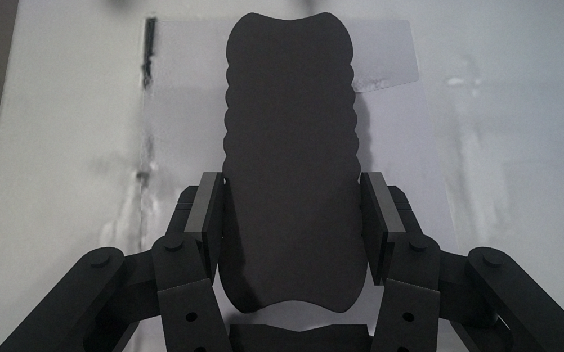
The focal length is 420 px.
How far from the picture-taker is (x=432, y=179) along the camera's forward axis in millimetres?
210

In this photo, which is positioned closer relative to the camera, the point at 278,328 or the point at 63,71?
the point at 278,328

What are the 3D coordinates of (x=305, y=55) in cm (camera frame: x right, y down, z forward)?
(1.0, -5.0, 17.3)

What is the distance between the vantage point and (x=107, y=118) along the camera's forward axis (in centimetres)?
22.1

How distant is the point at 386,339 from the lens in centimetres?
8.3

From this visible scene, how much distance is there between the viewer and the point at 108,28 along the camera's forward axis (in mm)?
239

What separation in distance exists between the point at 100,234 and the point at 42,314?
11.3 cm

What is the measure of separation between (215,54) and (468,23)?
5.79 inches

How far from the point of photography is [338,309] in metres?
0.143

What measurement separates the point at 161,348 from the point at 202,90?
0.131 meters

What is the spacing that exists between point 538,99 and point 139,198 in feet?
0.715

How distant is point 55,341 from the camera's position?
88mm

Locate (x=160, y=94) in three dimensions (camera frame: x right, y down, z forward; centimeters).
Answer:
(-6.6, -4.4, 22.5)

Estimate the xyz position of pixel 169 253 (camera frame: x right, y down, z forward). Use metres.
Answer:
(-0.030, 0.021, 0.111)

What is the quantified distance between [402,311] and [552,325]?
34 millimetres

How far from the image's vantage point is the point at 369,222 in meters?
0.139

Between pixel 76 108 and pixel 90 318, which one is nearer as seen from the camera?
pixel 90 318

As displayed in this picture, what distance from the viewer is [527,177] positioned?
0.692 feet

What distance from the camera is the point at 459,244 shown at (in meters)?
0.200

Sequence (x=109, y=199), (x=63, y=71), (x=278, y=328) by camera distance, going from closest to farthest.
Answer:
(x=278, y=328) → (x=109, y=199) → (x=63, y=71)

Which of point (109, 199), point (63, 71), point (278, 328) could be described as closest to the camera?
point (278, 328)

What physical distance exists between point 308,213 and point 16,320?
145mm
